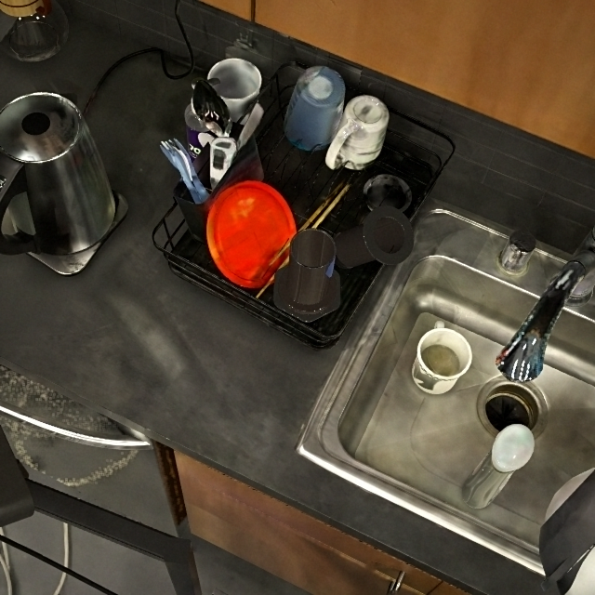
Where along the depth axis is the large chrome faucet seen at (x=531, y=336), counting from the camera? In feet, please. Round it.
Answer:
Approximately 4 ft
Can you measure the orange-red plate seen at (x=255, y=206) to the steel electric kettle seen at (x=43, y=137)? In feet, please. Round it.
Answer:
Approximately 1 ft
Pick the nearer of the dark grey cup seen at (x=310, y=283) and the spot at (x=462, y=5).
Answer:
The spot at (x=462, y=5)
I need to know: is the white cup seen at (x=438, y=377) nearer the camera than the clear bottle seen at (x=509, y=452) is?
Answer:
No
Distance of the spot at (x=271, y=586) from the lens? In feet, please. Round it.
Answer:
Approximately 7 ft
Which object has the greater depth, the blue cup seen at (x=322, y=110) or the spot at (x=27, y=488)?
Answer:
The blue cup seen at (x=322, y=110)
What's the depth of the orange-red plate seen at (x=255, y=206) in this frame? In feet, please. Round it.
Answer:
Approximately 4 ft
